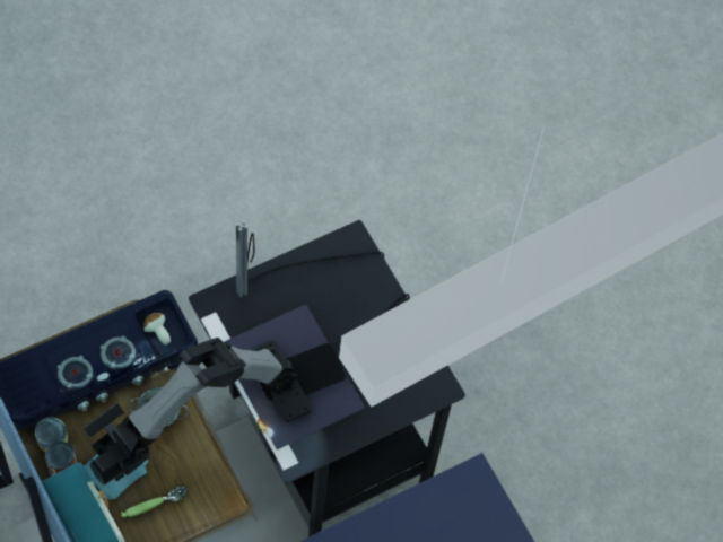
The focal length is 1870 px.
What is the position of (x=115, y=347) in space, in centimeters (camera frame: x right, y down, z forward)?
(-57.3, 17.8, 435.4)

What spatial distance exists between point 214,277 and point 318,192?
1.326 ft

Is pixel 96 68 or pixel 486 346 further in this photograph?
pixel 96 68

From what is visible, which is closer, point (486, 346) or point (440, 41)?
point (486, 346)

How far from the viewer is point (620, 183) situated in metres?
5.47

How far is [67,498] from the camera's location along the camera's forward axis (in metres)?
4.07

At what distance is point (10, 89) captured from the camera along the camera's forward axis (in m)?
5.50

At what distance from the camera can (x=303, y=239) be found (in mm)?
5331

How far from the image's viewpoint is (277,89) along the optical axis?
555.1 cm

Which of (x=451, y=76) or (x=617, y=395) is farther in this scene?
(x=451, y=76)

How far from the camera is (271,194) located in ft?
17.69

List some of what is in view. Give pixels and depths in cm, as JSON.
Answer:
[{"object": "toy mushroom", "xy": [153, 326], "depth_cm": 438.5}]

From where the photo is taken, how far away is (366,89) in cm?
556.8

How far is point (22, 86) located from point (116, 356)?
4.745ft

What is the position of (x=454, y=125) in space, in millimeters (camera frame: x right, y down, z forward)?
(276, -430, 5529)

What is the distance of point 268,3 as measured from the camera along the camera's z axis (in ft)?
18.65

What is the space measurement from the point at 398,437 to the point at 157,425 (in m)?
1.05

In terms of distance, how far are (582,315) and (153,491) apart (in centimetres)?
154.4
